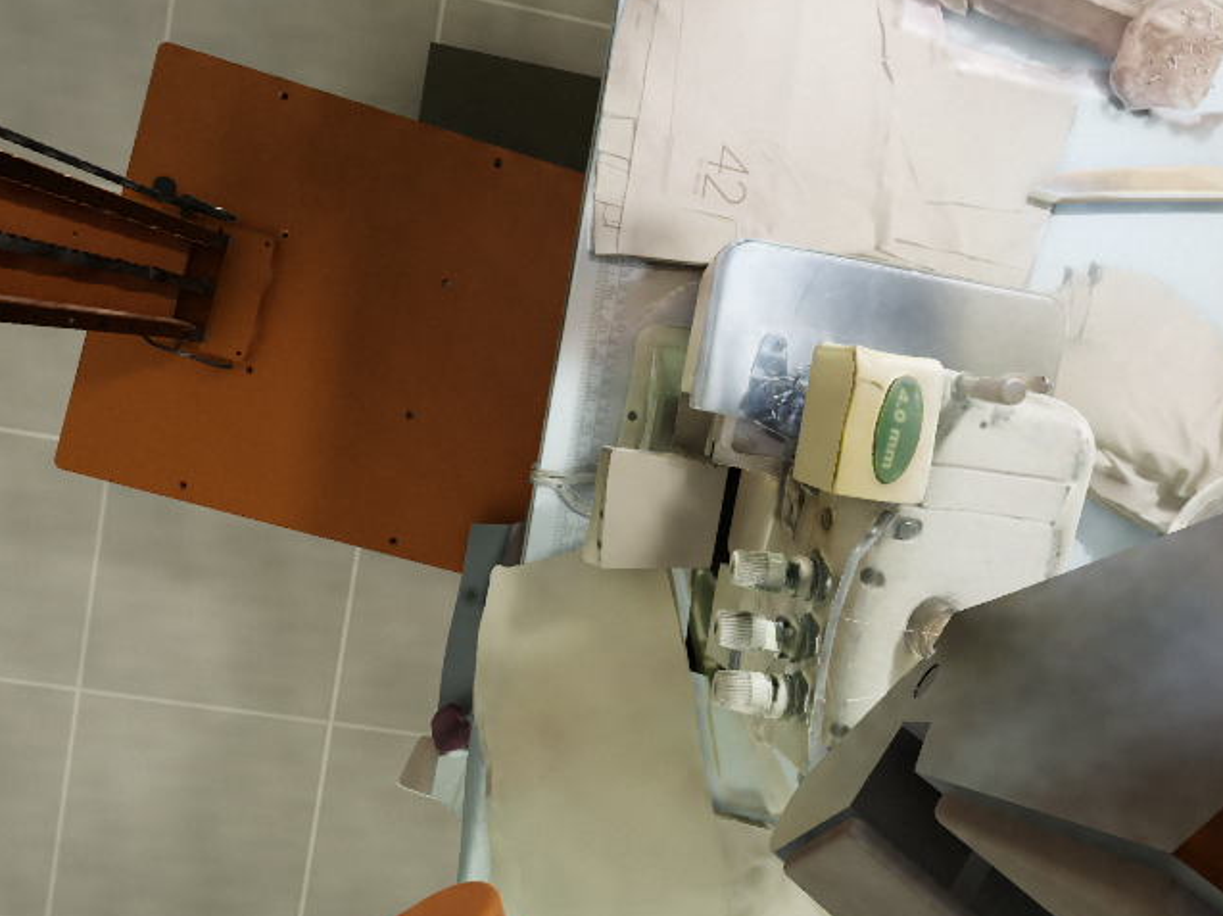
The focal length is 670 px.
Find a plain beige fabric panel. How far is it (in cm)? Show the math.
Location: (605, 819)
Edges: (499, 826), (708, 790)
Span in the image = √((708 - 499)² + (826 - 790)²) = 212 px
True span ≈ 15.6 cm
Depth = focal length · true span / span in the image = 670 · 15.6 / 212 = 49.3 cm
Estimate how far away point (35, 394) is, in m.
1.18
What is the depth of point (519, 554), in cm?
85.1
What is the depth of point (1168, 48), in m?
0.46
